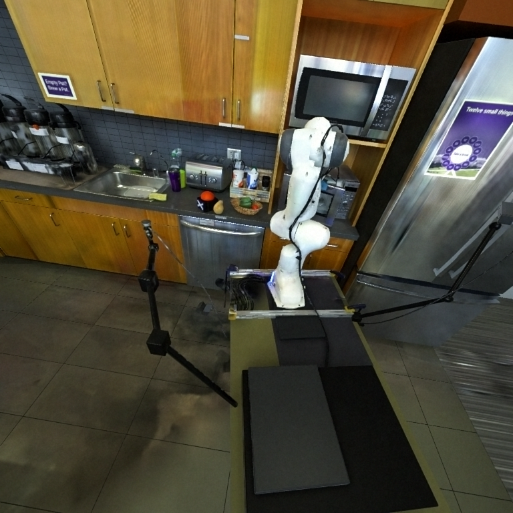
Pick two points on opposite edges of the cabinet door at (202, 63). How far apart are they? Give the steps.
Real size ≈ 30.8 cm
Opposite edges: (179, 63), (233, 63)
Apparent size = 233 - 179 = 54 px
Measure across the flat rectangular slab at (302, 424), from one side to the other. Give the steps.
Real size ≈ 23.8 cm
Opposite edges: (251, 430), (332, 421)
Apparent size = √((332 - 251)² + (430 - 421)²) = 81 px
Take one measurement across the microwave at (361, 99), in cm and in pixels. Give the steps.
Real size ≈ 53.3 cm
Opposite edges: (293, 89), (401, 105)
Apparent size = √((401 - 293)² + (105 - 89)²) = 109 px
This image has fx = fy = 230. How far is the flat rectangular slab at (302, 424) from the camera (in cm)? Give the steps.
Depth = focal length × real size / apparent size = 230 × 23.8 / 81 = 67.6 cm
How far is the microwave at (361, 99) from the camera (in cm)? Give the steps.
Depth = focal length × real size / apparent size = 230 × 53.3 / 109 = 112.5 cm
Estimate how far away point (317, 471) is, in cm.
57.2
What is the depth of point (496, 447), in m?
1.376
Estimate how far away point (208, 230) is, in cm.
150.4
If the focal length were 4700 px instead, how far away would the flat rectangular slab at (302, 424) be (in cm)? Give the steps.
Depth = focal length × real size / apparent size = 4700 × 23.8 / 81 = 1381.0 cm
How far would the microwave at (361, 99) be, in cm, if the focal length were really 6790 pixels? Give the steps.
Depth = focal length × real size / apparent size = 6790 × 53.3 / 109 = 3320.2 cm
